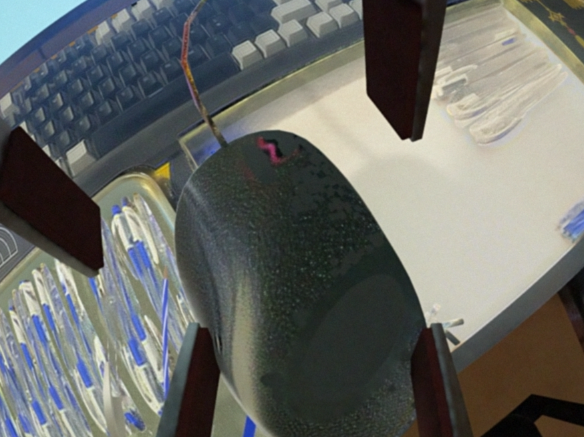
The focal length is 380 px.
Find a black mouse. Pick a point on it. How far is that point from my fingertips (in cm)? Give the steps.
Where the fingertips would meet: at (314, 348), depth ≈ 12.1 cm
Black mouse: at (331, 365), depth ≈ 11.3 cm
Forward = object depth - fingertip depth = 11.3 - 12.1 = -0.8 cm
Right of the fingertips ≈ 0.5 cm
Down from the fingertips ≈ 0.3 cm
Straight-line distance = √(forward² + right² + down²) = √((-0.8)² + 0.5² + 0.3²) = 1.0 cm
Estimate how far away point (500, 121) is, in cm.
22.6
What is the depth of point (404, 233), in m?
0.22
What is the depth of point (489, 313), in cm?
20.9
